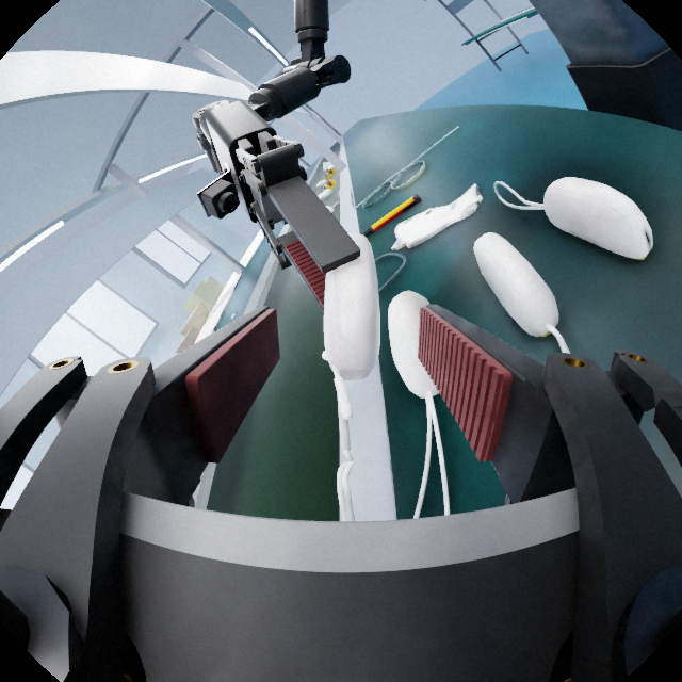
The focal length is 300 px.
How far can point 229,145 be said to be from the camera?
0.19 meters

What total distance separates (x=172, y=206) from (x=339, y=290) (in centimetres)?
158.8

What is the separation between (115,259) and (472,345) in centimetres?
123.5

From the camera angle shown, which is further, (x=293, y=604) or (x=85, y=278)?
(x=85, y=278)

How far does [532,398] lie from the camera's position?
0.04 metres

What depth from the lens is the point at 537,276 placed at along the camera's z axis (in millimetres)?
144

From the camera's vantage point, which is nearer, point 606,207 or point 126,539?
point 126,539

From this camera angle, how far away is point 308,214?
0.16m

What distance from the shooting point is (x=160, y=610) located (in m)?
0.01

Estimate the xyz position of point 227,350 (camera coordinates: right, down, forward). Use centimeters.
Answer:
(-2.7, 0.2, 6.9)

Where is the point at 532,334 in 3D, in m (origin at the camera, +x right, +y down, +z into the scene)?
(0.113, -0.004, 0.156)

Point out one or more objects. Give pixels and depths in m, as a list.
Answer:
- white rounded casing [351,343]: 0.146 m

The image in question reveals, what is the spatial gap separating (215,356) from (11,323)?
0.98 metres

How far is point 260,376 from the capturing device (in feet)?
0.32

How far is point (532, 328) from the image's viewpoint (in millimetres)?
150

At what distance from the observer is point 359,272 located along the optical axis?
0.507ft

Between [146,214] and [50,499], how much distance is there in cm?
153.3

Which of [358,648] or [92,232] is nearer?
[358,648]
